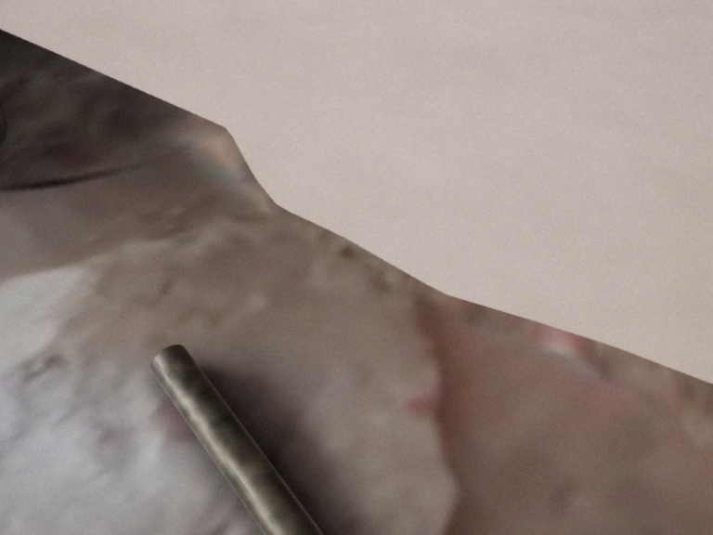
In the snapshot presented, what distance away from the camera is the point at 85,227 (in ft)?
0.75

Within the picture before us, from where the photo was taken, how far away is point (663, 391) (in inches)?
8.46

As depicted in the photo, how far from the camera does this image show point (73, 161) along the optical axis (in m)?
0.25

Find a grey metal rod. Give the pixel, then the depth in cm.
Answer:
[208, 412], 17.6 cm

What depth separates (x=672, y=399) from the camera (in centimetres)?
21.3

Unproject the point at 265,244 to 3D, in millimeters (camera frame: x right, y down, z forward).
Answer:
(-31, -8, 234)

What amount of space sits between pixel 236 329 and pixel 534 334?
0.313 feet

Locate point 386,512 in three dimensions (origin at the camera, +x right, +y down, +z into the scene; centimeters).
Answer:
(0.8, 6.3, 17.8)

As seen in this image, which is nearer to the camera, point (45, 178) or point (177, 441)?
point (177, 441)

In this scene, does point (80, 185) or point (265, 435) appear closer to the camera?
point (265, 435)

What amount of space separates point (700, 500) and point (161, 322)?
0.16 metres

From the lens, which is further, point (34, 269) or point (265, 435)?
point (34, 269)

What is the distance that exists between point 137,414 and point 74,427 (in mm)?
16

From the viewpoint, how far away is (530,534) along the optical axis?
0.18 meters

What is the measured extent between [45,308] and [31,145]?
0.253 ft

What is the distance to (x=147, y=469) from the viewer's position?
0.577 feet

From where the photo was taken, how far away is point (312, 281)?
0.23 metres

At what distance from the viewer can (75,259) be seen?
218 millimetres
